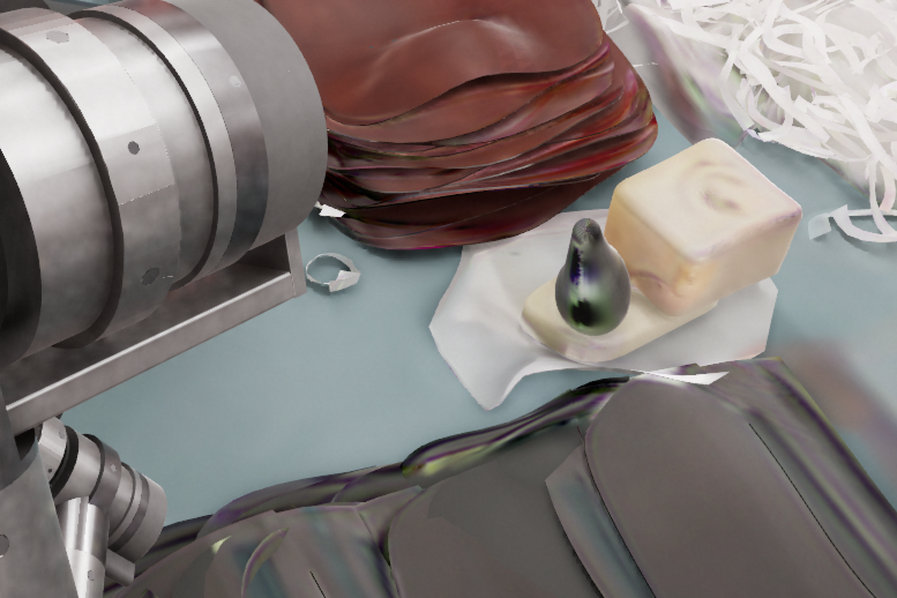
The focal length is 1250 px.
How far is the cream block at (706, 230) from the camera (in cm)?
105.6
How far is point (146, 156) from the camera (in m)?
0.36
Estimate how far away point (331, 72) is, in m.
1.09
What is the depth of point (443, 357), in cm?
103.3
